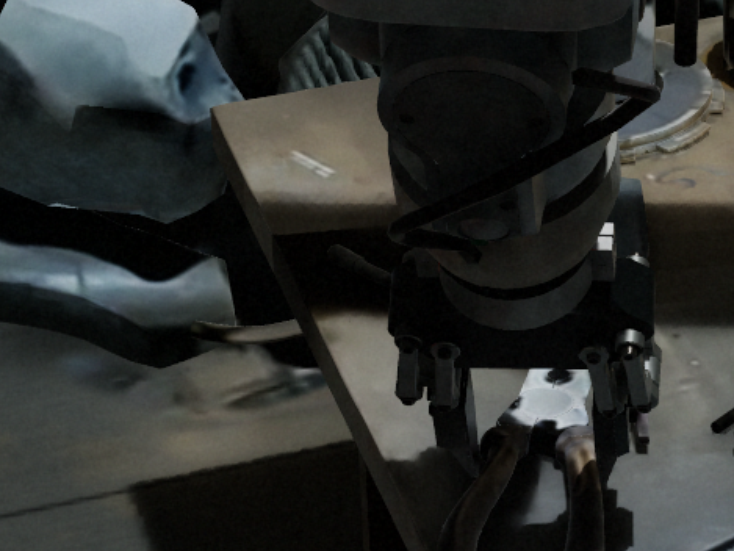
Input: What distance separates the point at (46, 172) from the camera, in meters? Number only.
Output: 1.95
Input: Please determine how far apart the brown handled pliers located at (570, 439) and the point at (448, 246) are. Use meters. Number only.
Output: 0.23
Input: How far away does the brown handled pliers located at (570, 439) sit from the point where this was shot, in meters? Number only.
Output: 1.48
